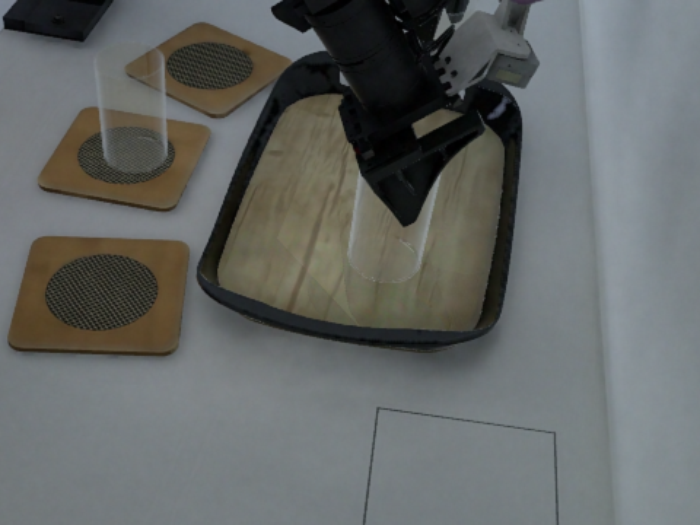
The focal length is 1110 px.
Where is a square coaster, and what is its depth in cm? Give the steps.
Location: (86, 279)
Edges: (19, 293), (185, 298)
Size in the image = √((185 − 19)² + (298 − 293)²) = 166 px
Physical size ≈ 15.0 cm
Depth = focal length × physical size / size in the image = 1110 × 15.0 / 166 = 100.3 cm
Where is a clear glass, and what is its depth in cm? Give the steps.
Location: (142, 142)
Edges: (128, 41), (133, 171)
Size in the image = √((133 − 128)² + (171 − 41)²) = 130 px
Physical size ≈ 13.2 cm
Depth = focal length × physical size / size in the image = 1110 × 13.2 / 130 = 112.7 cm
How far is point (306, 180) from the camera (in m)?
1.16
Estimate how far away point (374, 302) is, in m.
1.03
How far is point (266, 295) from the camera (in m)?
1.03
